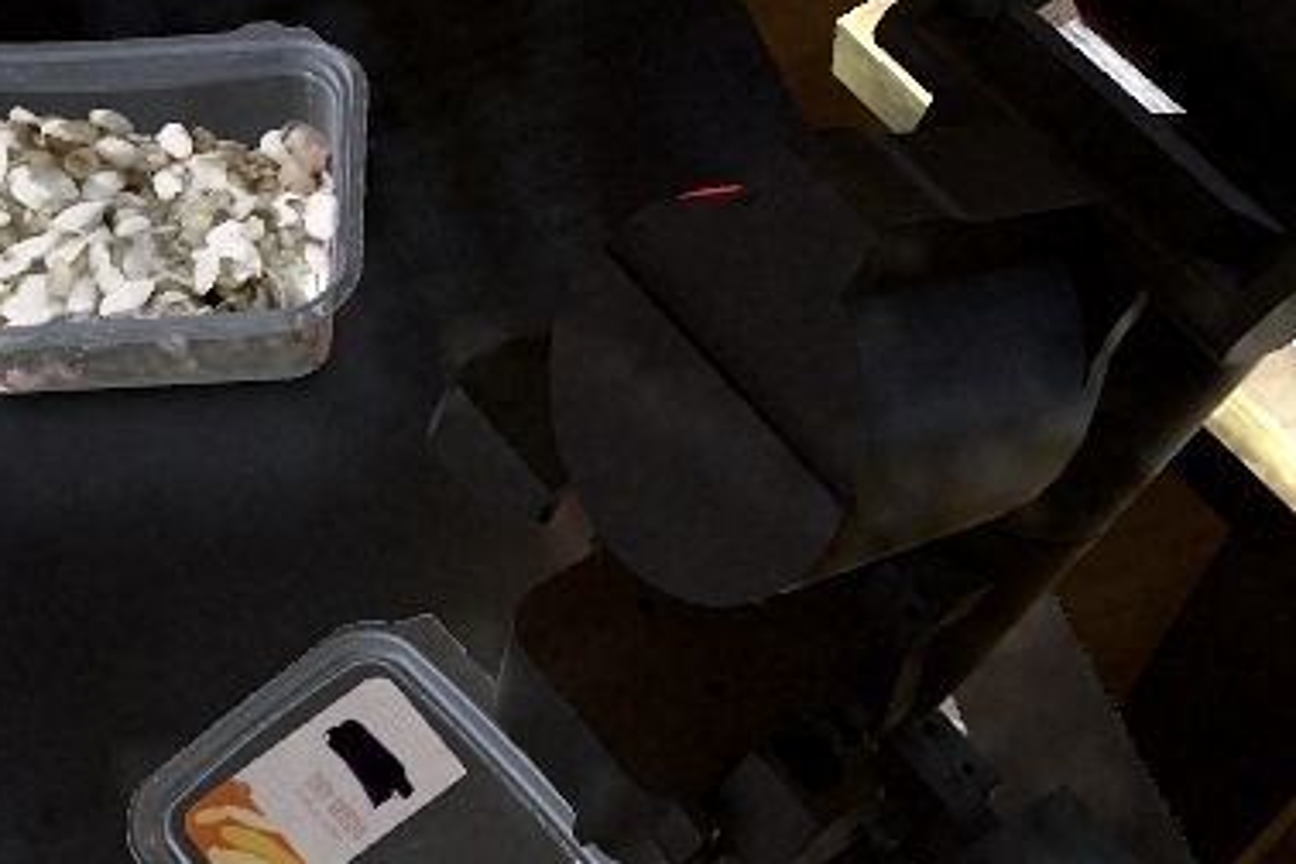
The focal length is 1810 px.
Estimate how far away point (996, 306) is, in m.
0.251
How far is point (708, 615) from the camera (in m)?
0.323
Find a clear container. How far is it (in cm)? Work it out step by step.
Position in the image: (142, 80)
Endpoints: (105, 41), (123, 386)
Apparent size = sqrt((123 - 105)^2 + (386 - 41)^2) = 345 px
True size: about 13.2 cm
Distance = focal length * true size / apparent size = 1810 * 13.2 / 345 = 69.3 cm
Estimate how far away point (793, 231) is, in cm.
23.3
